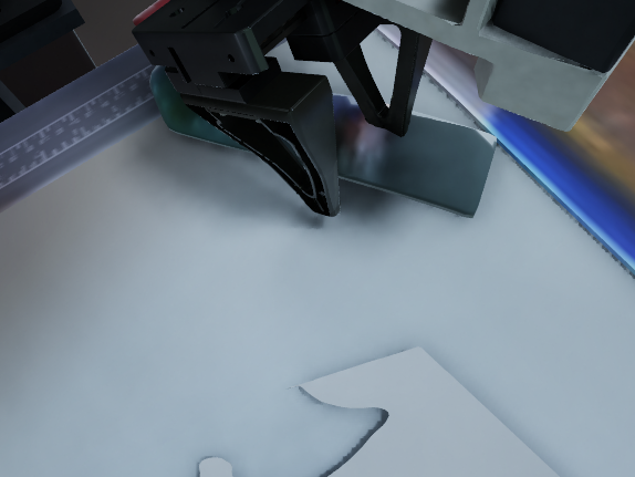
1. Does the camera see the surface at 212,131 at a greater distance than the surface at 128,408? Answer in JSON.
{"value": true}
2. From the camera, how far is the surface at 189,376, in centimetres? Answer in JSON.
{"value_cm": 21.6}
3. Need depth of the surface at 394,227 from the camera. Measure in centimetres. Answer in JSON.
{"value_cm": 23.7}
